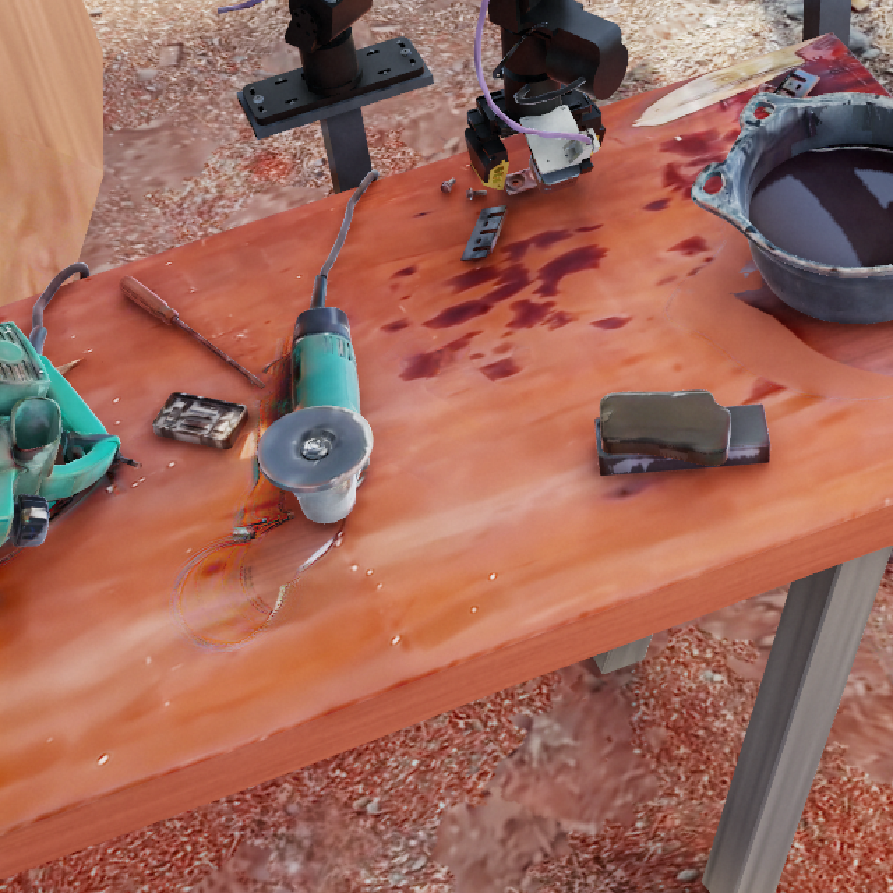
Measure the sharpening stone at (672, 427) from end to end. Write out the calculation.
Physical span ≈ 11.5 cm
Endpoints: (599, 427), (730, 427)
Apparent span = 730 - 599 = 131 px
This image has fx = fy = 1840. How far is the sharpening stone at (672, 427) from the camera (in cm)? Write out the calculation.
Distance = focal length · physical span / apparent span = 1840 · 11.5 / 131 = 161.5 cm
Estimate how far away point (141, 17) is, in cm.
362.6
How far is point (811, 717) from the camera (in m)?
1.935
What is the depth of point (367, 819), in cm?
234.9
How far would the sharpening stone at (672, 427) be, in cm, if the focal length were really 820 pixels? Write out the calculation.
Distance = focal length · physical span / apparent span = 820 · 11.5 / 131 = 72.0 cm
